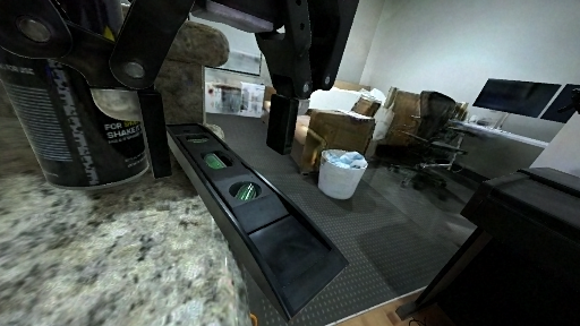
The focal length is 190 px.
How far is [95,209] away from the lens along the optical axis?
0.10m

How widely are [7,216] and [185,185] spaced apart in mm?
77

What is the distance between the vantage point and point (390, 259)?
1.18 m

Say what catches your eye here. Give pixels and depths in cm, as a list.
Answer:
- white round bin (349,179): 154.5 cm

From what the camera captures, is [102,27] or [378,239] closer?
[102,27]

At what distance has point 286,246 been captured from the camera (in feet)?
0.30

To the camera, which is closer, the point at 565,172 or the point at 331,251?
the point at 331,251

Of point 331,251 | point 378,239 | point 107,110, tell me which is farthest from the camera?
point 378,239

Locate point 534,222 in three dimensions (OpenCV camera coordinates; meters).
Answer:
(0.614, 0.150, 0.467)

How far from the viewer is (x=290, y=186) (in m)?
1.74

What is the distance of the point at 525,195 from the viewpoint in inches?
20.33

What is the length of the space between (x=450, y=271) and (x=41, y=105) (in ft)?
3.83

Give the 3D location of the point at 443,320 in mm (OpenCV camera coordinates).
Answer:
(747, 769, 903)

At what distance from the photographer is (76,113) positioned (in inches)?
3.81

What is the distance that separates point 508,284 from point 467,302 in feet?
0.70

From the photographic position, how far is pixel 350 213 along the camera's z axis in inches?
60.27

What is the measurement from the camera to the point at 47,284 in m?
0.07

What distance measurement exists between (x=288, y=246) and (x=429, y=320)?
4.162 feet
